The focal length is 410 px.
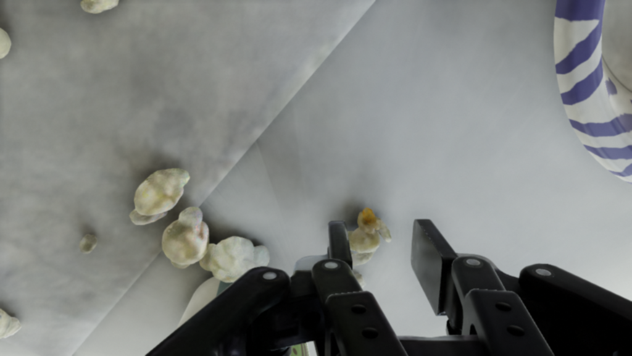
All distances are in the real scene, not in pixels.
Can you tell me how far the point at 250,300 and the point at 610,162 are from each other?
0.401 ft

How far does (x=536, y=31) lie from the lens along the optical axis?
0.148 metres

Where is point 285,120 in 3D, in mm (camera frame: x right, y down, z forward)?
(-12, -23, 163)

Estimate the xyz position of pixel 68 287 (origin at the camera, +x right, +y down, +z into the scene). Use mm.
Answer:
(-121, 53, 201)

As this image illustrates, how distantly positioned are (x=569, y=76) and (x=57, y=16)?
0.165m

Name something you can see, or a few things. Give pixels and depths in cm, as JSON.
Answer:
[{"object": "popcorn", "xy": [189, 242], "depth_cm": 17.0}]

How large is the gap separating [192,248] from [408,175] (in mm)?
96

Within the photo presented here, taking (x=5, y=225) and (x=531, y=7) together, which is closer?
(x=531, y=7)

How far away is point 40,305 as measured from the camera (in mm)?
207

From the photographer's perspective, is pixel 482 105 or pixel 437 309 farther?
pixel 482 105

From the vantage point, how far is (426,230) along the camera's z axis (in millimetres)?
154

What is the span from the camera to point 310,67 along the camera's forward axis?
151 millimetres

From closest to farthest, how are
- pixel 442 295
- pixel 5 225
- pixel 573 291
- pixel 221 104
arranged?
pixel 573 291
pixel 442 295
pixel 221 104
pixel 5 225

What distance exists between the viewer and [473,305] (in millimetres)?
99

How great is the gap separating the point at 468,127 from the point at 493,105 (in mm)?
12

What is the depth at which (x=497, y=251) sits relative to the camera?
0.198 m

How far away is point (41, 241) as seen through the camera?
0.615 feet

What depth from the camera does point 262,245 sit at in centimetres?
19.3
